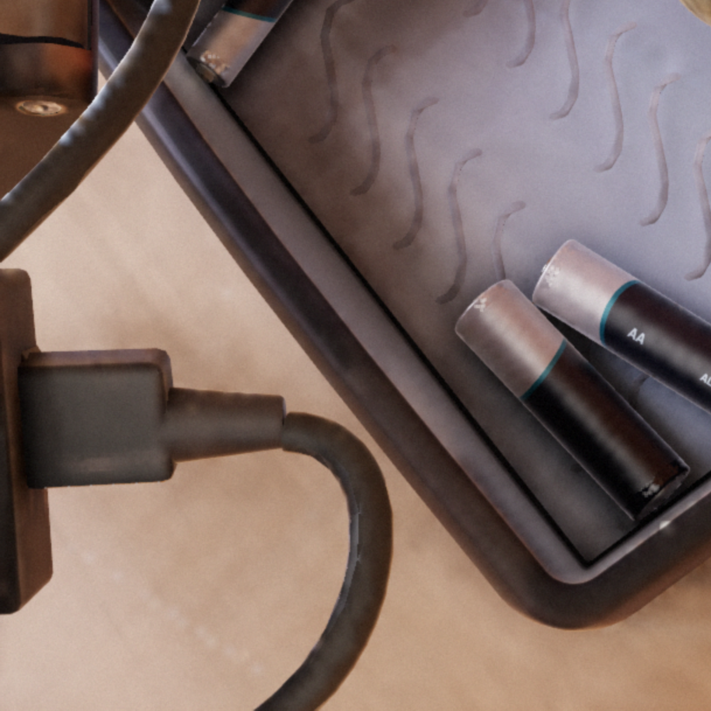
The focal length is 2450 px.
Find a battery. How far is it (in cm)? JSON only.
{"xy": [624, 441], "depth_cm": 44.2}
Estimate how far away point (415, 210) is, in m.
0.474
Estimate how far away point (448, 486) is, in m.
0.407
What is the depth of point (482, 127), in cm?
47.8
